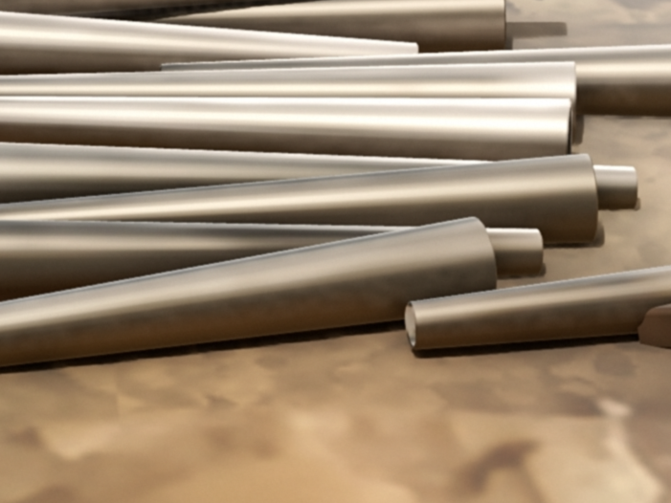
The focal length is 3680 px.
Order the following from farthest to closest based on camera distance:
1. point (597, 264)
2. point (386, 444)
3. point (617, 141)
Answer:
1. point (617, 141)
2. point (597, 264)
3. point (386, 444)

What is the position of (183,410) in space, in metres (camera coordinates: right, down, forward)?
(-0.032, 0.033, 0.772)

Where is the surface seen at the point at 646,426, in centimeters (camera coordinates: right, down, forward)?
(6.5, 3.7, 77.2)

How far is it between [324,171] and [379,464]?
11.8 centimetres

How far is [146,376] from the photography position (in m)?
0.785

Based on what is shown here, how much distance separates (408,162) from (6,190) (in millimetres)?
94

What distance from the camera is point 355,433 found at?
0.766 metres

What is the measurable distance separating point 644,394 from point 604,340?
2.5cm

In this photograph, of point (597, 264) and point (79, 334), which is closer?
point (79, 334)

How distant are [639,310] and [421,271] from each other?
48 millimetres

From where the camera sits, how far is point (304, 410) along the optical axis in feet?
2.541

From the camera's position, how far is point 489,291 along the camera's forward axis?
2.625ft

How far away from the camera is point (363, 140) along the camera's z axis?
88.0cm

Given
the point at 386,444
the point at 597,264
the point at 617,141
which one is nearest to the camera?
the point at 386,444

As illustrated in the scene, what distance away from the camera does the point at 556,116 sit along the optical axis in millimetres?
875

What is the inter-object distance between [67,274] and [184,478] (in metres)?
0.081

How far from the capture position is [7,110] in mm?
894

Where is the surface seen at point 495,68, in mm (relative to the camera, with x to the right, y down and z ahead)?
(39, -45, 902)

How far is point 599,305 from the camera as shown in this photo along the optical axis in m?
0.799

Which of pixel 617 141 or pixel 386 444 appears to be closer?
pixel 386 444

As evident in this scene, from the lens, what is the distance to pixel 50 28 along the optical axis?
0.933m

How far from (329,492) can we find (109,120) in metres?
0.176
